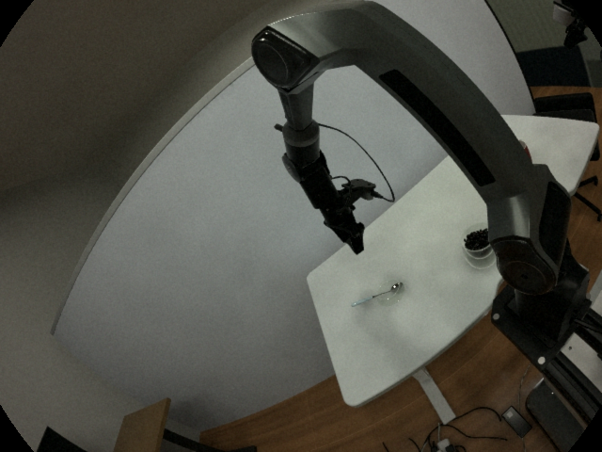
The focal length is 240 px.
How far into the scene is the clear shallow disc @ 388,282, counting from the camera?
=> 25.3 in
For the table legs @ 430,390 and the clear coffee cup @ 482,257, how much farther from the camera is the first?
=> 16.7 in
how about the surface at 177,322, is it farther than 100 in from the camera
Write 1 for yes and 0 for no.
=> 0
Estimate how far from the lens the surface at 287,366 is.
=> 48.5 in
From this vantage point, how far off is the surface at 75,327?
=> 38.1 in
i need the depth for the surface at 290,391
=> 52.4 in
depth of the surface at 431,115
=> 5.6 in
